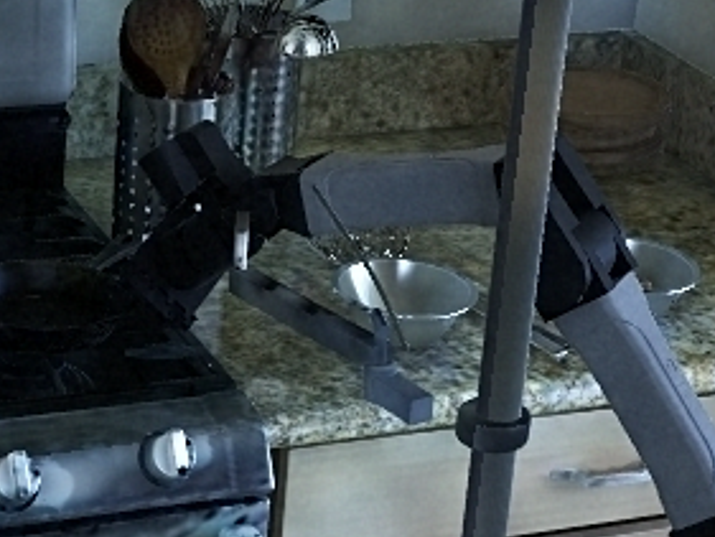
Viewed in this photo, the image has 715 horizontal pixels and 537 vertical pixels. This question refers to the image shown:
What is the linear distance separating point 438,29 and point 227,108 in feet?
1.720

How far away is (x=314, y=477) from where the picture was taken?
2164mm

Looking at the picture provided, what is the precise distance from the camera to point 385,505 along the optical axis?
2212 millimetres

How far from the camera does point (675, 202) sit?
2673 mm

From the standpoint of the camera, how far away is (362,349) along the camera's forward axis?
165.5 centimetres

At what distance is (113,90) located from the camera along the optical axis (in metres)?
2.618

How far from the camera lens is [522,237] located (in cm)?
162.1

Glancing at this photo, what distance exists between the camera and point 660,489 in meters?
1.885

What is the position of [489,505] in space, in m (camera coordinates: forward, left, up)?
(1.701, -0.094, -0.169)

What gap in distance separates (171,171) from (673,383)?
45.3cm

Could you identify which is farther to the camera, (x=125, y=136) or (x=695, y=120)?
(x=695, y=120)

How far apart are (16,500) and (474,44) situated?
42.18 inches

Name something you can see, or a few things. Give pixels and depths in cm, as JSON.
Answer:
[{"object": "black frying pan", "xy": [77, 296], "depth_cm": 220.7}, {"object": "black stovetop", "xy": [199, 367], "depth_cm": 213.3}, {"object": "brown wooden slotted spoon", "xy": [159, 11], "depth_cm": 236.2}]

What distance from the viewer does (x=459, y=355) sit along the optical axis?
2258mm

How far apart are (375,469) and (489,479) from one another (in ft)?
1.654

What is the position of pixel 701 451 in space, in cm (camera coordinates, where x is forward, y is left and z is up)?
(186.4, -26.6, -14.2)
